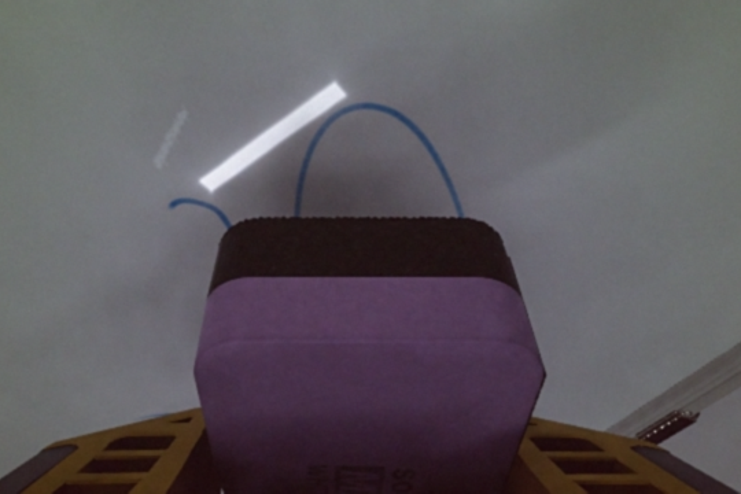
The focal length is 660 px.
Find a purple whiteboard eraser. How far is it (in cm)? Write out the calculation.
Location: (379, 316)
Opposite edges: (196, 354), (540, 354)
Span in pixels = 540 − 196 = 344 px
Real span ≈ 4.6 cm
Depth = focal length × real span / span in pixels = 660 × 4.6 / 344 = 8.8 cm
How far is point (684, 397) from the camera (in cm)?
21.7
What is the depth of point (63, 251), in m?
0.173
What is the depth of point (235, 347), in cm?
8.7
